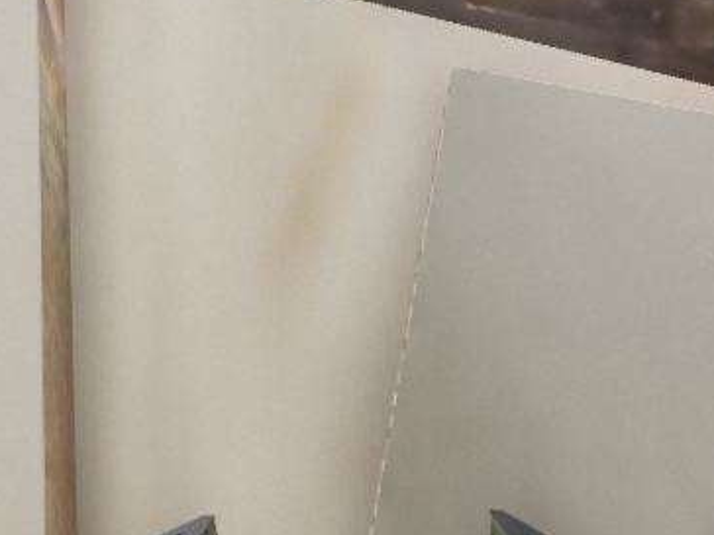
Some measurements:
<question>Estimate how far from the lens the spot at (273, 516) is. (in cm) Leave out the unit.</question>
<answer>16.5</answer>
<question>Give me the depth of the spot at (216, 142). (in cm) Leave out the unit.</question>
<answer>18.6</answer>
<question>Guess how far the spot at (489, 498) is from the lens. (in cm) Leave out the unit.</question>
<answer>14.8</answer>
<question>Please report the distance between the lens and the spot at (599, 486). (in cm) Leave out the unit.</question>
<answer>14.9</answer>
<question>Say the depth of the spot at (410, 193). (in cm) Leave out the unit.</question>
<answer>18.3</answer>
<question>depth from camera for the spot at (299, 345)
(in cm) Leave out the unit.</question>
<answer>17.4</answer>
